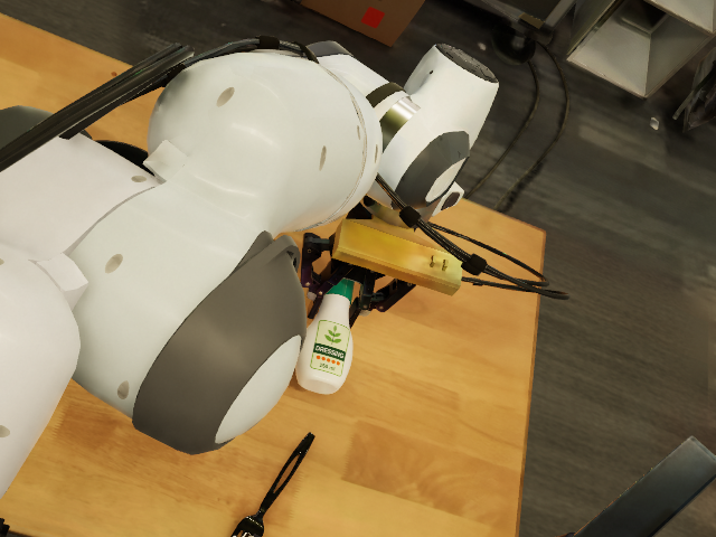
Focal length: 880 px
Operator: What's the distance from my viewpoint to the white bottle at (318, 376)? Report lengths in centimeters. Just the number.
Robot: 96
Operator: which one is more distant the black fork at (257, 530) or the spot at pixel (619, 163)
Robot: spot at pixel (619, 163)
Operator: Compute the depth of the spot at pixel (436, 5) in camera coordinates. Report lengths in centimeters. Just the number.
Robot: 254
